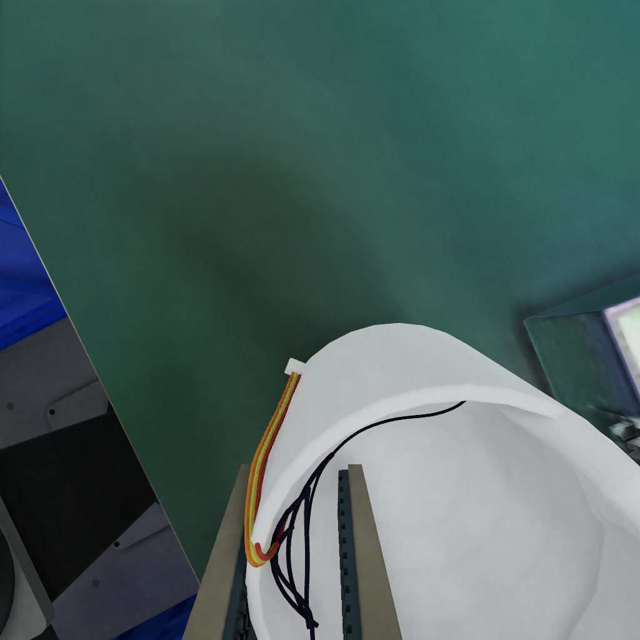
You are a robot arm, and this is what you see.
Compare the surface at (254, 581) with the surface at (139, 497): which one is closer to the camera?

The surface at (254, 581)

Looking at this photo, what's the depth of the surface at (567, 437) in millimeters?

89 mm

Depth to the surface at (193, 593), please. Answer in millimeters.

677 mm

